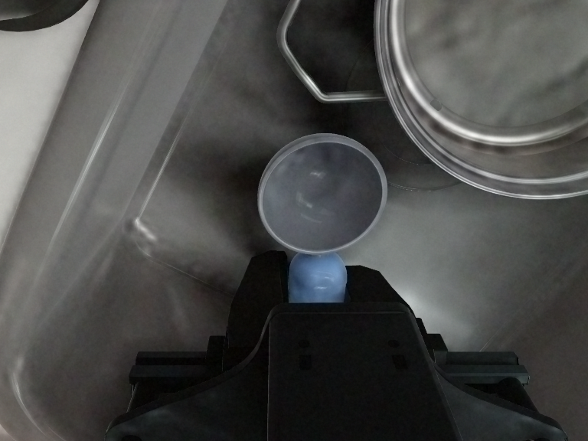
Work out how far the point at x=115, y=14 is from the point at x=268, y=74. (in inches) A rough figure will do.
approximately 3 inches
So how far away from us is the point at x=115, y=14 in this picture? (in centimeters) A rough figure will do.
approximately 9 centimeters
